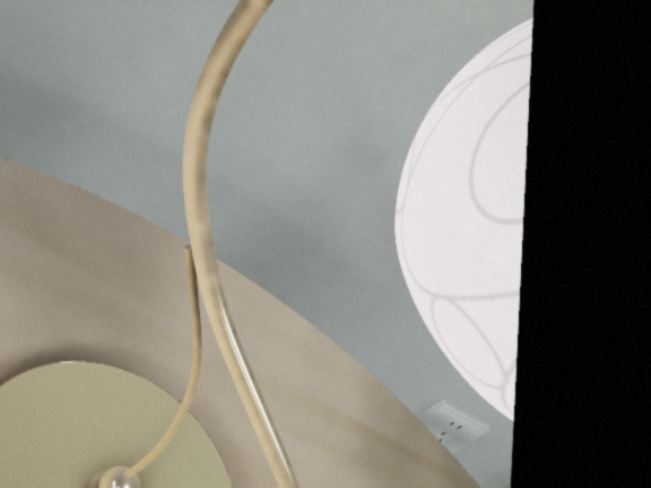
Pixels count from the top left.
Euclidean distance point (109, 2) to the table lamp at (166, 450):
52.0 centimeters
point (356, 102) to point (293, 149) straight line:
9.0 centimeters
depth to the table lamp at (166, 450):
45.9 centimeters
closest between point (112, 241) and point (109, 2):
Point (112, 241)
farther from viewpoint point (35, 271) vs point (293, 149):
Point (293, 149)
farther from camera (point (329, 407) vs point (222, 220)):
Point (222, 220)
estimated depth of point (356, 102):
88.8 centimeters
